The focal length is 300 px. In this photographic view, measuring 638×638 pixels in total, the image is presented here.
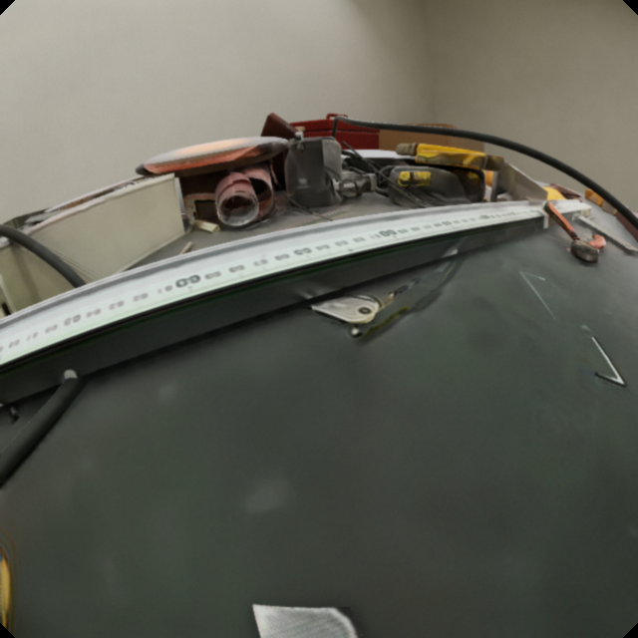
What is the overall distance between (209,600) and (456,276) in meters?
0.166

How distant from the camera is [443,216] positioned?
0.184 meters

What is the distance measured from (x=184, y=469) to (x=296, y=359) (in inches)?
2.02

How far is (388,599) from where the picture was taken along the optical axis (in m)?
0.040

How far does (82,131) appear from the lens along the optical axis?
48.9cm

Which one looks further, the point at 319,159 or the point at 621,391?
the point at 319,159

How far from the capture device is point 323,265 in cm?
12.3

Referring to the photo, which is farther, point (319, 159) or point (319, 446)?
point (319, 159)

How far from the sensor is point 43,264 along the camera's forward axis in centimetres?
12.2

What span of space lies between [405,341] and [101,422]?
0.110 metres

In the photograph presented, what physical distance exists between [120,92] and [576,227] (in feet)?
3.286

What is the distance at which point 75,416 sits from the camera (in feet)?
0.257

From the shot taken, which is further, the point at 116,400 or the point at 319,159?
the point at 319,159

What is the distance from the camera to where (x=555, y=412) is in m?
0.072

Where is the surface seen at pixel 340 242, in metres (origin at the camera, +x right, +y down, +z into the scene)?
(0.010, -0.035, 0.137)

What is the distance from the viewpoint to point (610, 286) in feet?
0.454

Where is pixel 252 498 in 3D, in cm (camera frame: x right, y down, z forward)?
(-1.5, 4.2, 6.1)
